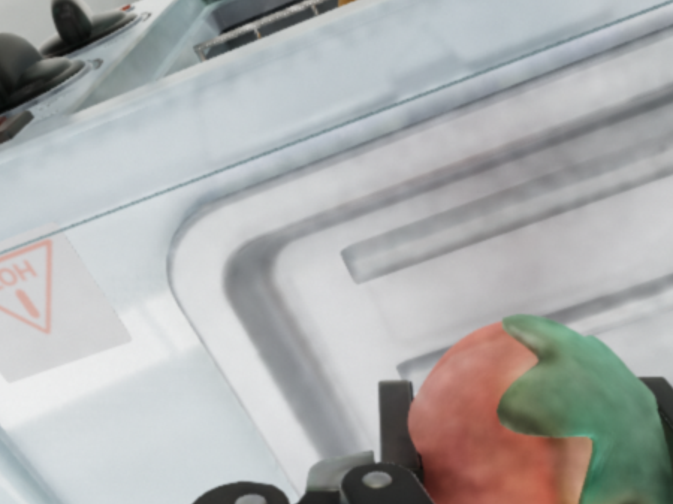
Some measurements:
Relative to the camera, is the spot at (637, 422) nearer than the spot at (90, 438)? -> Yes
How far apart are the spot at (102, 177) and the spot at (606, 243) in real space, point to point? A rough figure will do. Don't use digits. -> Eleven centimetres
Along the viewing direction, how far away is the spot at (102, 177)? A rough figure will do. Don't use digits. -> Seventeen centimetres
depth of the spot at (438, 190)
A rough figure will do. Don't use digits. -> Eighteen centimetres
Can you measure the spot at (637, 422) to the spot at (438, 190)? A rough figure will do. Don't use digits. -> Seven centimetres
